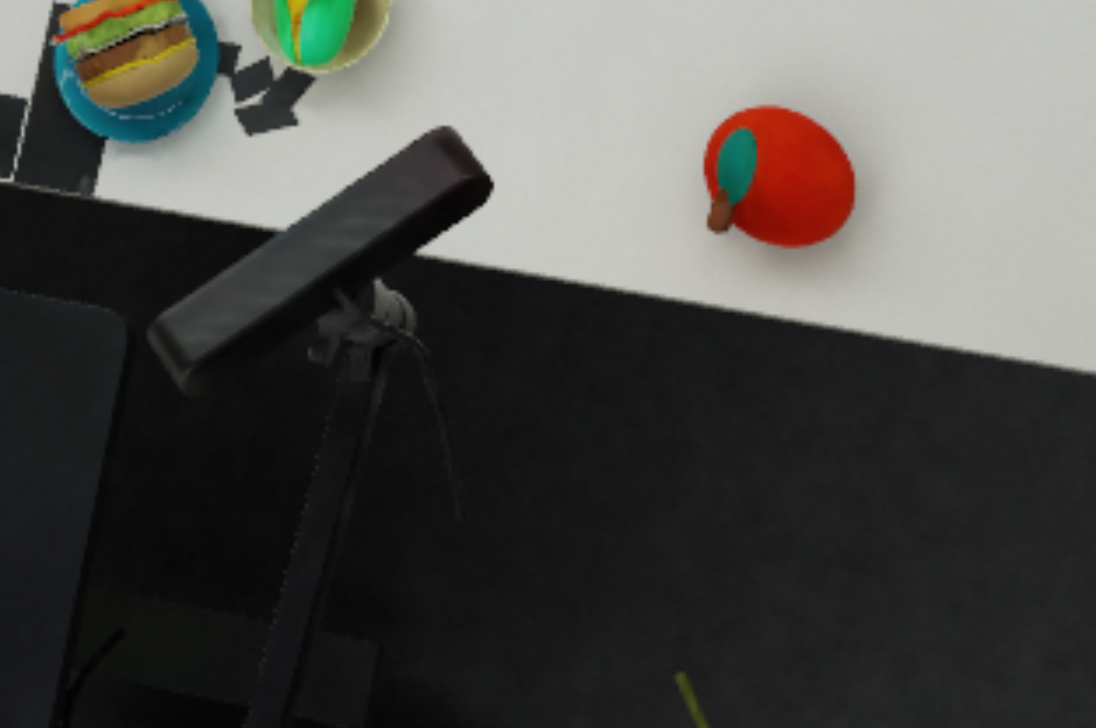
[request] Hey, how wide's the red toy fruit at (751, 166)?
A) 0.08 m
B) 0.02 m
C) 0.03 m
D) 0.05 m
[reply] A
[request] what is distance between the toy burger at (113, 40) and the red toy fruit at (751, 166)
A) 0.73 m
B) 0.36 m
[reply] B
